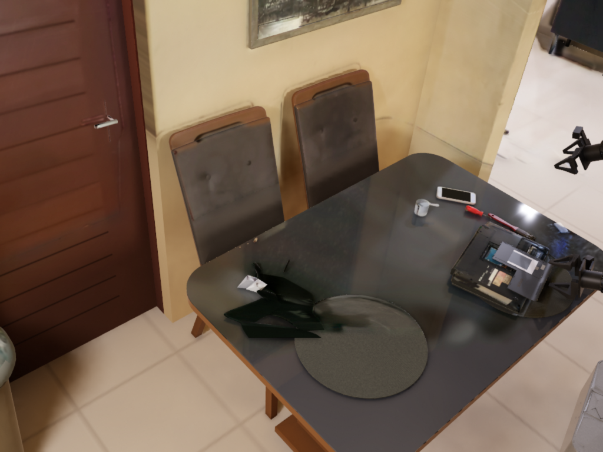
### How much distance lies between the surface at [580, 356] and the grey round placemat at [382, 351], point to point, in feet? Number only.
4.9

### How far does the black laptop at [490, 273] lie from the point of view of this shot, in feet? Number only.
6.6

### Which object, the surface at [580, 356] or the grey round placemat at [382, 351], has more distance to the camera?
surface at [580, 356]

### What is the depth value of the white smartphone at [449, 195], in feet? Number only.
7.7

### Find the real distance, not the image one, between the black laptop at [490, 273] and the white smartphone at [449, 195]. Give it in feet. Number only.
1.5

### How far back from the lens is the surface at [321, 152], in feet? Number only.
8.5

### distance camera the surface at [314, 179]
Give it in feet. Number only.
8.6

### What's the depth of the surface at [153, 282] in this frame, in feet? Number only.
9.0

